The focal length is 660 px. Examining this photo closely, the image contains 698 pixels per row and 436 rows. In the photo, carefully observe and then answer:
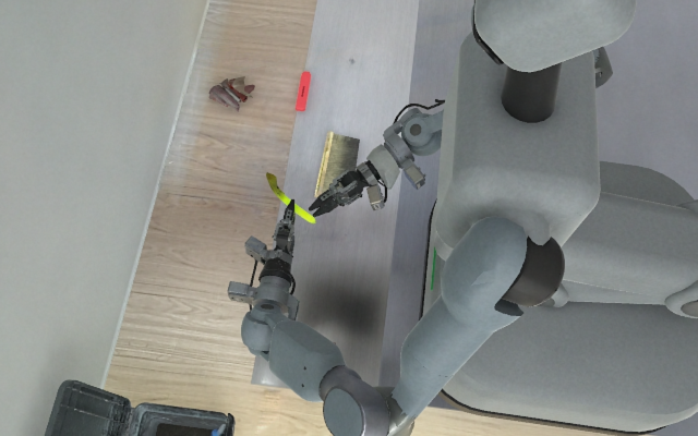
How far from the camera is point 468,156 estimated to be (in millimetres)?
870

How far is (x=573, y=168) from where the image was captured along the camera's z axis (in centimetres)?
85.6

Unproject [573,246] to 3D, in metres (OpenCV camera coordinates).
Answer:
(0.395, 0.051, 1.163)

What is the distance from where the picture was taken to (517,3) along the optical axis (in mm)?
666

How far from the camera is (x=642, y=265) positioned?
46.23 inches

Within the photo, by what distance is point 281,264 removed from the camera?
1.363 meters

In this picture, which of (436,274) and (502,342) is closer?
(502,342)

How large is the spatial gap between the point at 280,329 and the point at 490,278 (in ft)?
1.670

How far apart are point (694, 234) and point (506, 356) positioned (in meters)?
0.412

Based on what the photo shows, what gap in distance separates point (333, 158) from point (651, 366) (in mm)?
915

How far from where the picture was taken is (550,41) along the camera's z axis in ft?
2.252

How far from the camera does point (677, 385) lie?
127.8 cm

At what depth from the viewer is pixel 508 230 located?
32.43 inches

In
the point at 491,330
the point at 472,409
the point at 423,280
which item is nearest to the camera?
the point at 491,330

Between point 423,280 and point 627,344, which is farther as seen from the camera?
point 423,280

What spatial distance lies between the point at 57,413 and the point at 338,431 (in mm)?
513

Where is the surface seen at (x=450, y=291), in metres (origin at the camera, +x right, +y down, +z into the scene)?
(0.133, 0.096, 0.863)
